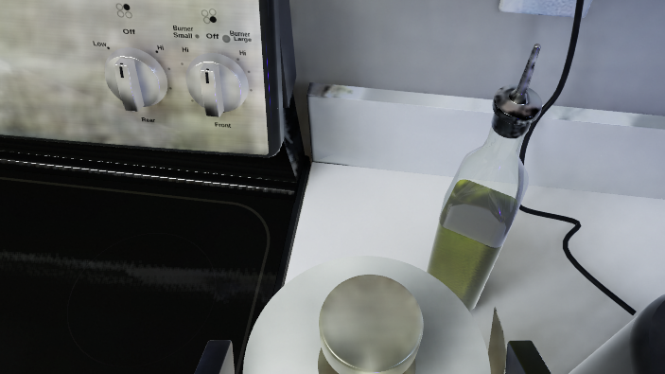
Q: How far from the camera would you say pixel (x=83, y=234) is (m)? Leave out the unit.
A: 0.613
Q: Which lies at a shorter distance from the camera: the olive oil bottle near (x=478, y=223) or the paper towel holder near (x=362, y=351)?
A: paper towel holder
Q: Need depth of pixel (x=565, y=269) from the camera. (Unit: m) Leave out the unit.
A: 0.574
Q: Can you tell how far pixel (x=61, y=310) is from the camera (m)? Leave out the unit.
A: 0.560
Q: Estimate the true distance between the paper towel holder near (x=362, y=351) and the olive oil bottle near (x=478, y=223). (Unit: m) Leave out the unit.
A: 0.274
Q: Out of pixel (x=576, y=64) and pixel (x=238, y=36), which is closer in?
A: pixel (x=238, y=36)
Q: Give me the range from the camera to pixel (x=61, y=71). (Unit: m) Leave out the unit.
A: 0.481
